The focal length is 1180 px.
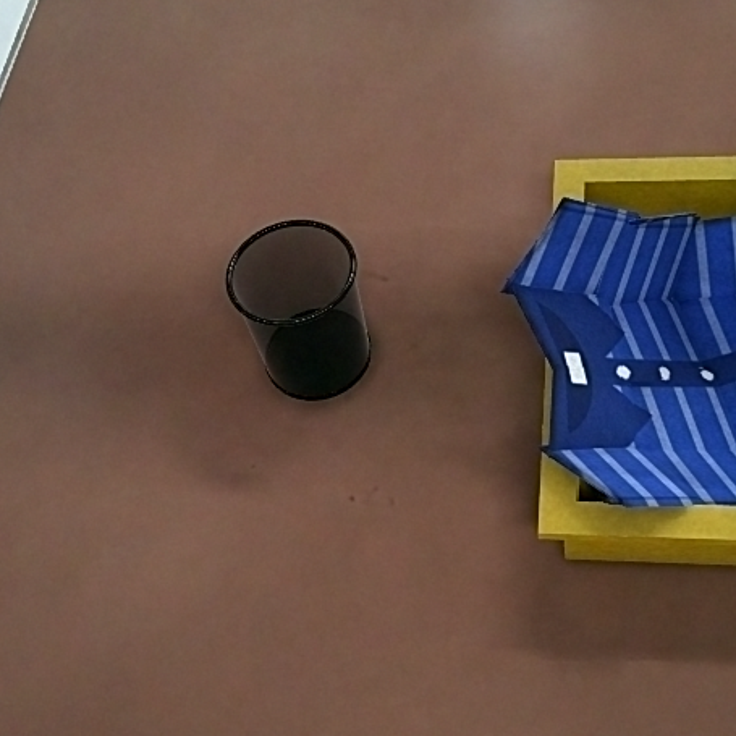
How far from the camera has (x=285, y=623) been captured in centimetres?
76.9

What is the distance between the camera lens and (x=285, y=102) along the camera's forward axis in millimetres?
1038

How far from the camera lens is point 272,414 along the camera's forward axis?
860 millimetres

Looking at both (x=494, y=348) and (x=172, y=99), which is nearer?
(x=494, y=348)

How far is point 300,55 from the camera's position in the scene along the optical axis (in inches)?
42.07

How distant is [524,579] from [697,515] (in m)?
0.125

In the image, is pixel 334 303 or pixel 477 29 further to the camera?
pixel 477 29

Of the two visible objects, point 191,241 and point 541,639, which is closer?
point 541,639

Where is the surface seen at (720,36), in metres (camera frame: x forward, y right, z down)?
(0.997, 0.299, -0.281)

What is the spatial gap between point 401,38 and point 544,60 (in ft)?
0.435

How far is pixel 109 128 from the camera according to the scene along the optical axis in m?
1.056

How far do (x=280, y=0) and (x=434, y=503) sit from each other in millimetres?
553

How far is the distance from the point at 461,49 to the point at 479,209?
18.6cm

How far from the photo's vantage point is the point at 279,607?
30.57 inches

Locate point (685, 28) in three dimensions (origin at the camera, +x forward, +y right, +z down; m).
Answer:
(1.010, 0.272, -0.291)

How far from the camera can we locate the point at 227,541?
81.0cm

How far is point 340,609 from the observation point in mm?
769
